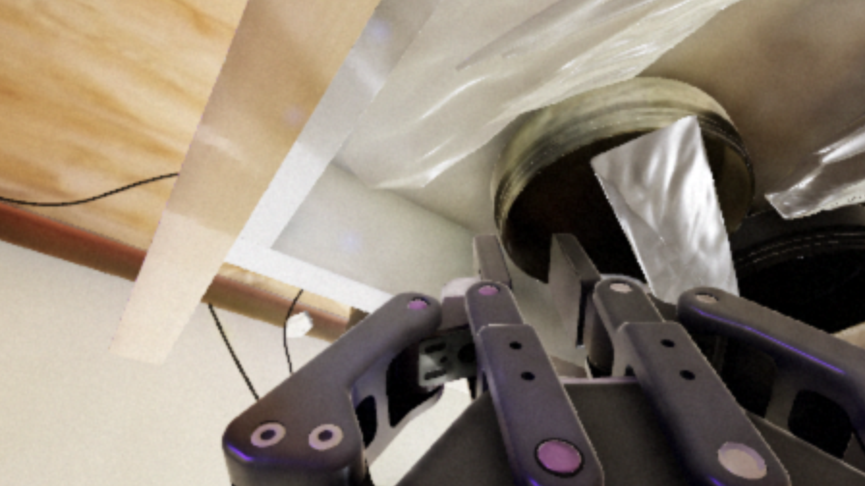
What up/down adjustment of the end effector, in its own frame, centers it on the silvery packet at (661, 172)? [centimetres]
Answer:
2.7 cm up.
Is the separation between the spot at (325, 197) and the tool tip below 20 cm?
Answer:
Yes.
How far is the silvery packet in front of your fingers, counting only the gripper's forward direction? [centimetres]
Answer:
1.8 cm.
Is the arm lined up on the spot at (767, 132), give or take 5 cm?
Answer:
No.
Which way is the silvery packet from the gripper, left or right?
Answer:
Right.
